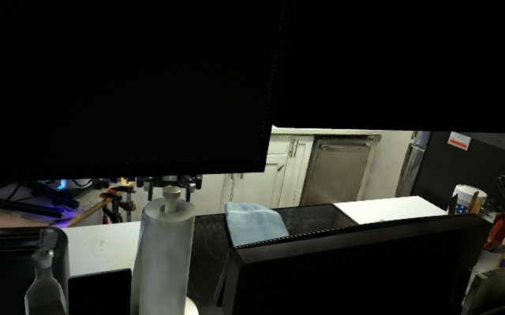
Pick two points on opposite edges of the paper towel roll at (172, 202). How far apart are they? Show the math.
Actual size: about 5.7 cm
Edges: (172, 185), (172, 213)
Apparent size = 213 - 185 = 28 px
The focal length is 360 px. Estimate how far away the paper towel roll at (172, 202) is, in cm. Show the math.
Depth = focal length * actual size / apparent size = 360 * 5.7 / 28 = 73.3 cm
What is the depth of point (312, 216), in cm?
142.5
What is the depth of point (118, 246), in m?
1.058
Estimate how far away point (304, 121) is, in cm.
52.2
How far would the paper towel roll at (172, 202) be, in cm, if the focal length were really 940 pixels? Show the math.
Depth = focal length * actual size / apparent size = 940 * 5.7 / 28 = 191.4 cm
